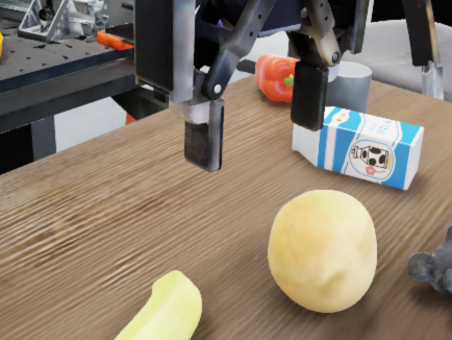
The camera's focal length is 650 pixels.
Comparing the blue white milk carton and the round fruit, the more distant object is the blue white milk carton.
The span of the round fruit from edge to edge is 6.1 centimeters.
